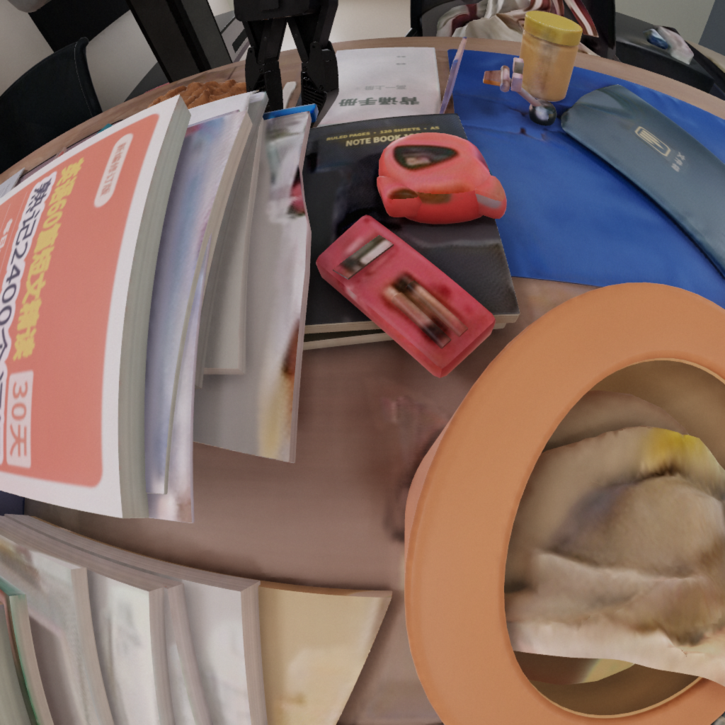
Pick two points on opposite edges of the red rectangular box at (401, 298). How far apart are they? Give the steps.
Real size ~ 4.6 cm
Opposite edges: (378, 325), (432, 263)
Apparent size = sqrt((432 - 378)**2 + (325 - 263)**2) = 82 px
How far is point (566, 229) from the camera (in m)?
0.257
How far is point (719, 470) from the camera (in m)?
0.081
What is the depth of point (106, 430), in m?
0.099
